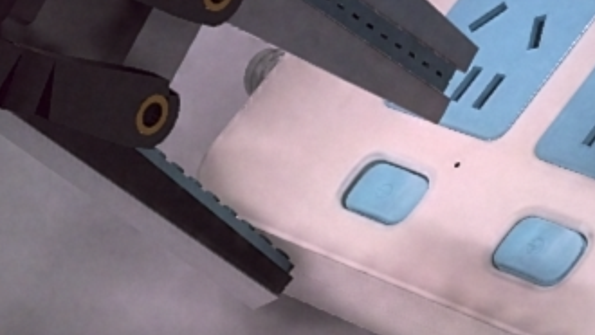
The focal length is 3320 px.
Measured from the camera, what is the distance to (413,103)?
1.726ft

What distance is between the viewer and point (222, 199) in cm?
61.0

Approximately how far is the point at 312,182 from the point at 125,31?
12.8 cm

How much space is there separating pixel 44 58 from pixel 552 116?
14.3 cm

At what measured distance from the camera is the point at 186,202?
59.6 centimetres

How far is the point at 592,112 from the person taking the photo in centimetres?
56.8

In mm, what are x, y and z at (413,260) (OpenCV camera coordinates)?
(20, 16, 570)

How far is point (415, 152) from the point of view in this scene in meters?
0.59

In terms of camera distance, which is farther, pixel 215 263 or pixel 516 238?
pixel 215 263

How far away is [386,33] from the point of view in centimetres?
51.6

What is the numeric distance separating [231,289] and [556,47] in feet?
0.26

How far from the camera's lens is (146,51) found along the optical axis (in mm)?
476

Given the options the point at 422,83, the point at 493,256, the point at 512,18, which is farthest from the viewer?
the point at 512,18

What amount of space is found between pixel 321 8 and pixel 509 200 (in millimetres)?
77

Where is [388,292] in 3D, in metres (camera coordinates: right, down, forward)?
(0.016, 0.022, 0.577)

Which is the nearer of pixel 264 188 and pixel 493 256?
pixel 493 256

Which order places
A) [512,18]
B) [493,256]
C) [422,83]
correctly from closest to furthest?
[422,83] < [493,256] < [512,18]

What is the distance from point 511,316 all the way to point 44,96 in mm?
118

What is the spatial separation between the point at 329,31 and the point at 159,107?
40mm

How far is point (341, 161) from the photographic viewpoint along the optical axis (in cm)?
59.8

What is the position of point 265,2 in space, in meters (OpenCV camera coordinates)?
(-0.005, -0.024, 0.492)

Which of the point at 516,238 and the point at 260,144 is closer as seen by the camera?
the point at 516,238

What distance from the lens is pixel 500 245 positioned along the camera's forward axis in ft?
1.84
